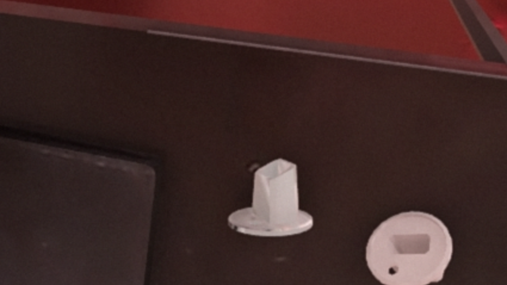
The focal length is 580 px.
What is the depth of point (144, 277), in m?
0.265
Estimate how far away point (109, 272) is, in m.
0.267
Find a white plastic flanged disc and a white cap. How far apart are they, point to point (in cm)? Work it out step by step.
White plastic flanged disc: at (408, 234), depth ≈ 23.1 cm
White cap: at (278, 181), depth ≈ 22.2 cm
Gap in the image plane ≈ 5.6 cm
Depth gap = 23.1 − 22.2 = 0.9 cm
Distance = √(gap in the image plane² + depth gap²) = √(5.6² + 0.9²) = 5.7 cm
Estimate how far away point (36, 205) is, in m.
0.259
